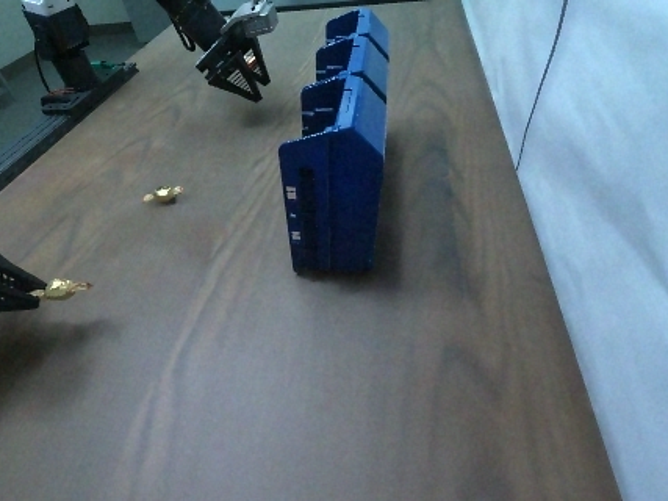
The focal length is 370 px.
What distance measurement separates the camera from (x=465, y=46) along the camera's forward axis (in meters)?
0.782

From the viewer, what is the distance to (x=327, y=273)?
391 millimetres

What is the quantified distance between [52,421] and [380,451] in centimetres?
27.0

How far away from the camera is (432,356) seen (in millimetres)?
322

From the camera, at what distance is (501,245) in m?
0.403

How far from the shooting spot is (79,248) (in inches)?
17.41

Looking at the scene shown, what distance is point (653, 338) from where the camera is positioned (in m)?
0.231

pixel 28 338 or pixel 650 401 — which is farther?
pixel 28 338

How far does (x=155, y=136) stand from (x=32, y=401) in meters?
0.452

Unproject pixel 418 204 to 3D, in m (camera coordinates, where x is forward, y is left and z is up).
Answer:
(0.456, -0.100, 0.056)

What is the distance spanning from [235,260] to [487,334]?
262 mm

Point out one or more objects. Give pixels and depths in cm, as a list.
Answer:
- gold wrapped candy [160,193]: 47.8 cm

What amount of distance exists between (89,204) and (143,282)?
19.6 centimetres

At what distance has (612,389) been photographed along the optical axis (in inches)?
10.60

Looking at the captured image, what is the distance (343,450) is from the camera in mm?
275

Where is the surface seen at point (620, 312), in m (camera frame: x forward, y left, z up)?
(0.265, -0.193, -0.042)

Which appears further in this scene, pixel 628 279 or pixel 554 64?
pixel 554 64

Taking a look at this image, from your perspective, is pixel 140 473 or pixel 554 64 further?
pixel 554 64
